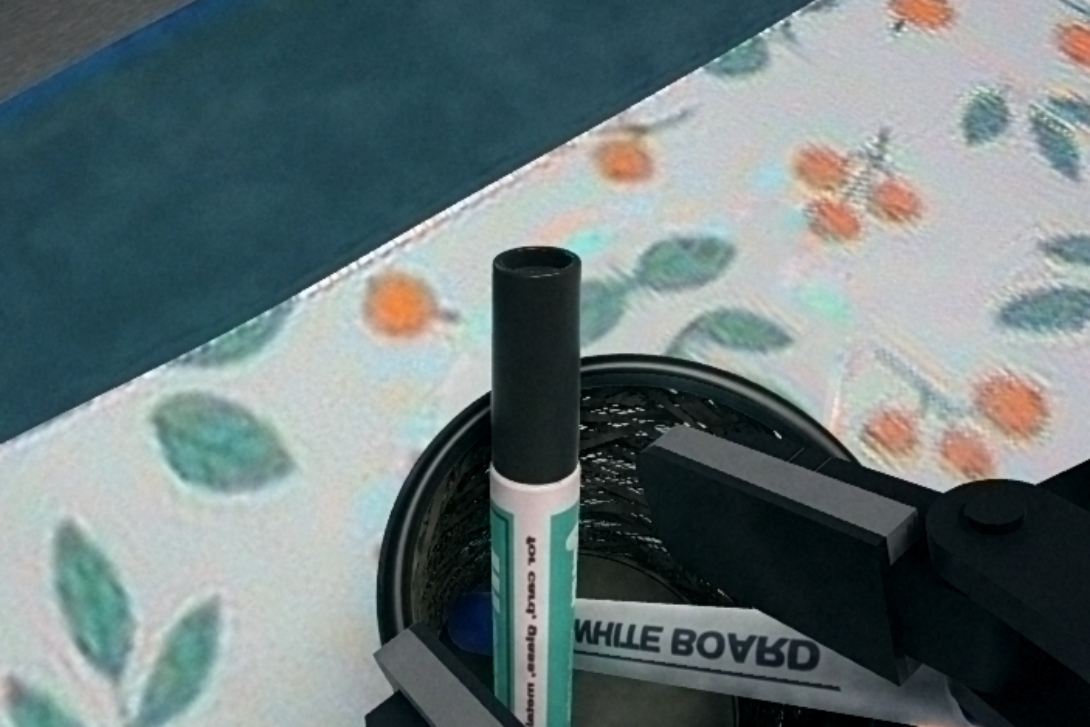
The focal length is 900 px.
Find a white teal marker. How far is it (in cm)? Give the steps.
Location: (523, 549)
Opposite edges: (493, 615), (575, 615)
Apparent span = 575 − 493 = 82 px
True span ≈ 1.6 cm
Depth = focal length × true span / apparent span = 900 × 1.6 / 82 = 17.6 cm
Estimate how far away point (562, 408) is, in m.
0.147
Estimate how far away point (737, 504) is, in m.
0.108
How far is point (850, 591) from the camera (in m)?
0.099
